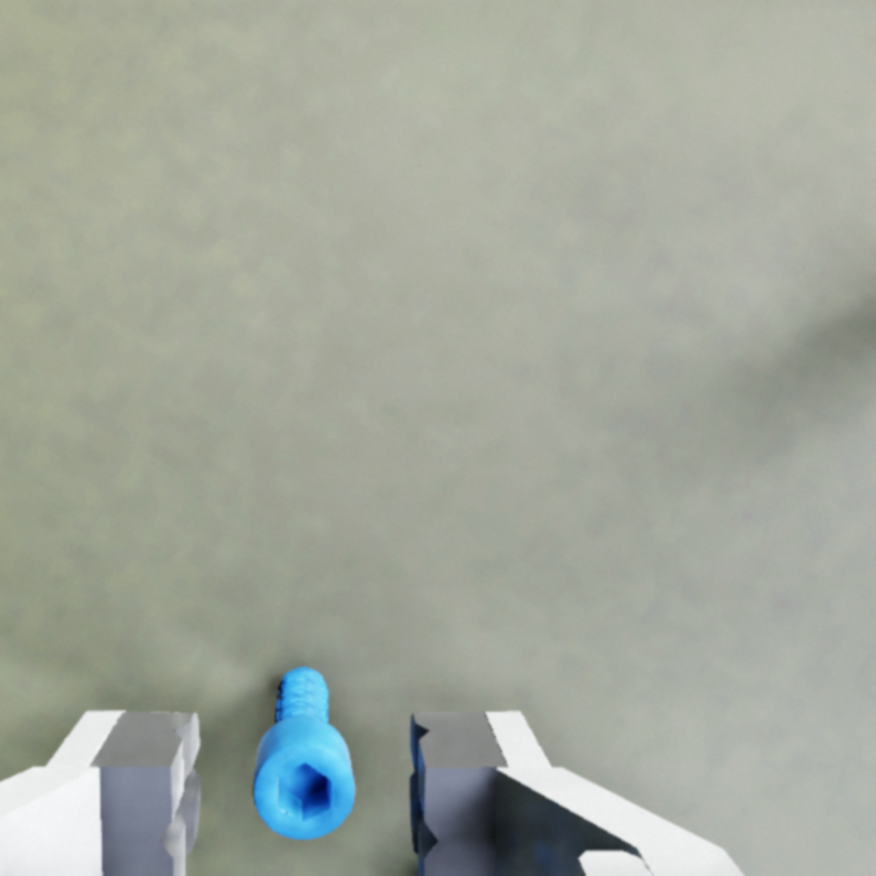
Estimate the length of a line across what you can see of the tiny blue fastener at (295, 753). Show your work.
Actual span ~ 1.1 cm
Endpoints: (257, 753), (348, 753)
Apparent span = 348 - 257 = 91 px
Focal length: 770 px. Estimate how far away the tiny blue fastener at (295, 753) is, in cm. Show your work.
Distance = focal length * actual span / apparent span = 770 * 1.1 / 91 = 9.3 cm
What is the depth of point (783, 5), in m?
0.11
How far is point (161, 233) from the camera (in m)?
0.12
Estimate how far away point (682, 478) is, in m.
0.12
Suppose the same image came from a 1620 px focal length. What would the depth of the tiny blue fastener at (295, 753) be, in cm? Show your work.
Distance = focal length * actual span / apparent span = 1620 * 1.1 / 91 = 19.6 cm
